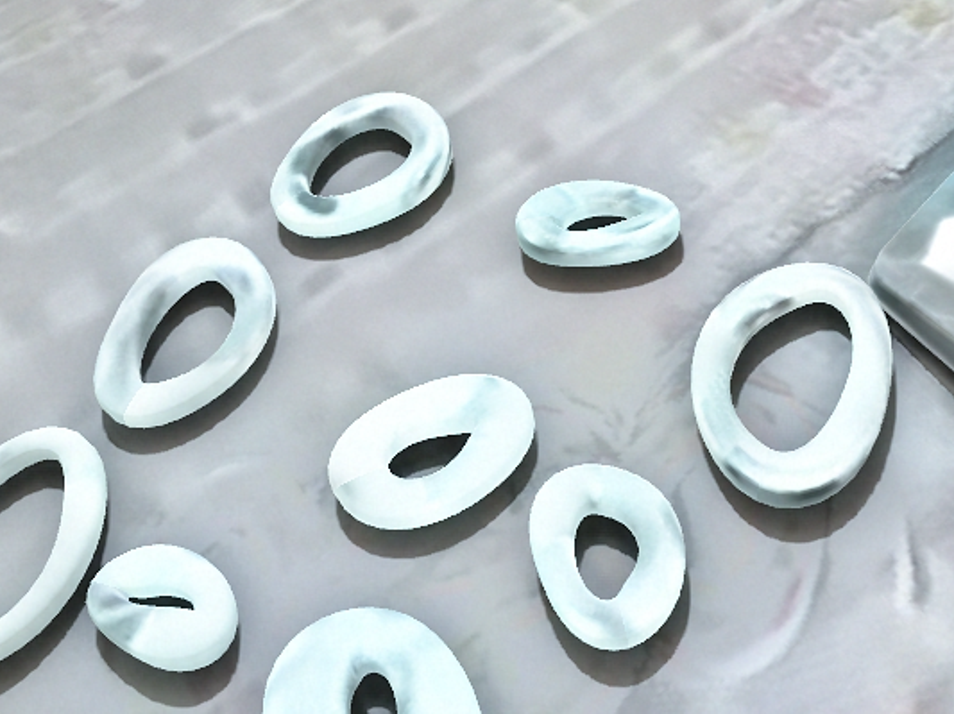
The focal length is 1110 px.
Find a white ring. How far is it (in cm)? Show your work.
Location: (124, 360)
Opposite edges: (105, 410), (257, 258)
Size in the image = sqrt((257 - 105)^2 + (410 - 258)^2) = 215 px
Physical size ≈ 4.4 cm
Depth = focal length * physical size / size in the image = 1110 * 4.4 / 215 = 22.7 cm
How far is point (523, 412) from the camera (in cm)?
21.4
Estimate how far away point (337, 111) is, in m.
0.258
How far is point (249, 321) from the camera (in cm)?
23.1
